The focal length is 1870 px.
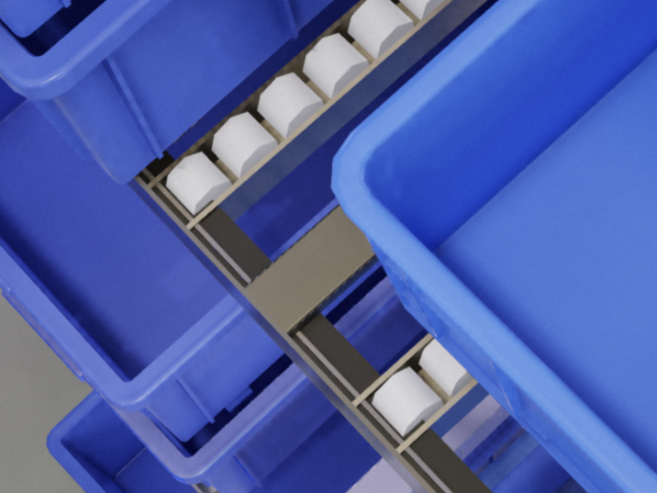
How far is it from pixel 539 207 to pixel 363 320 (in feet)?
1.37

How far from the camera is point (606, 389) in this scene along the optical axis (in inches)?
39.14

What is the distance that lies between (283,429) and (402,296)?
0.53m

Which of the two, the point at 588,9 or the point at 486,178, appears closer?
the point at 588,9

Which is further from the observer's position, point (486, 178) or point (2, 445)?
point (2, 445)

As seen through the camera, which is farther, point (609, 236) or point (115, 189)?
point (115, 189)

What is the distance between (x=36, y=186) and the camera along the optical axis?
1524mm

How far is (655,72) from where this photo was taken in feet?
3.46

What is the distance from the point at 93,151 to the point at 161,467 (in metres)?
1.20

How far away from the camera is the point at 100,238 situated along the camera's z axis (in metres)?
1.50

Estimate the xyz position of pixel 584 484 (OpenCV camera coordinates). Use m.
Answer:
(0.133, 0.123, 0.973)

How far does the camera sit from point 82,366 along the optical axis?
1.28m

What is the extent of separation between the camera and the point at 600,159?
3.414 feet

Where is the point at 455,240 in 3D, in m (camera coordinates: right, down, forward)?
(0.070, -0.003, 1.039)

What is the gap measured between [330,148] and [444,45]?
0.12m

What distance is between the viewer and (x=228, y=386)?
1404mm

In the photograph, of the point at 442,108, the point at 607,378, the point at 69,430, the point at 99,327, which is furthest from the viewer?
the point at 69,430

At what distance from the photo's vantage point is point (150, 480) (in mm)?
2183

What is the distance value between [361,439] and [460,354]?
1.16 metres

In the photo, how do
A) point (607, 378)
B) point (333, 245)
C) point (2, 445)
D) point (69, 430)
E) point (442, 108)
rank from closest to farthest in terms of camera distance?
point (442, 108) → point (607, 378) → point (333, 245) → point (69, 430) → point (2, 445)

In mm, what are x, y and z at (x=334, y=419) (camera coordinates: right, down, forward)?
(7, 200, 2173)

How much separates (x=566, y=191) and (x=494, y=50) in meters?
0.15

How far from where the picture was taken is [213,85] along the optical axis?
105.8 centimetres
